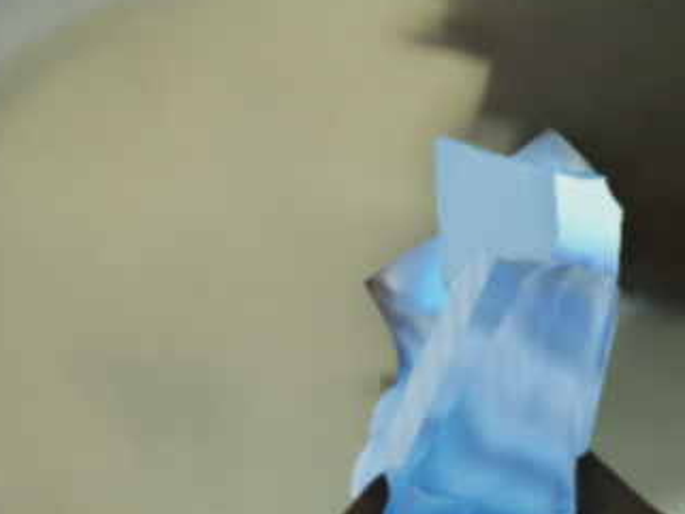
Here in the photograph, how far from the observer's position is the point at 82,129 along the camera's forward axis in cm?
17.7

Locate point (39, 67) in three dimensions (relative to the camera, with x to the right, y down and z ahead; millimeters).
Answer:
(-70, -43, 176)

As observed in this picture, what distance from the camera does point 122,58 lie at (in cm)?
17.0

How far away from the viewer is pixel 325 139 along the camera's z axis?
15.9 centimetres

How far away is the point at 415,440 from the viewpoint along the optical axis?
0.085 m

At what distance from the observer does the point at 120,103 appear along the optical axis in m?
0.172

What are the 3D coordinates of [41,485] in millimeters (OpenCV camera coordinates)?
(-99, 85, 207)

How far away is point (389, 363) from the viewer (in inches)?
6.53

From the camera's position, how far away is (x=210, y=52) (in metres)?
0.163

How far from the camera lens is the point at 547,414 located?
0.082 m
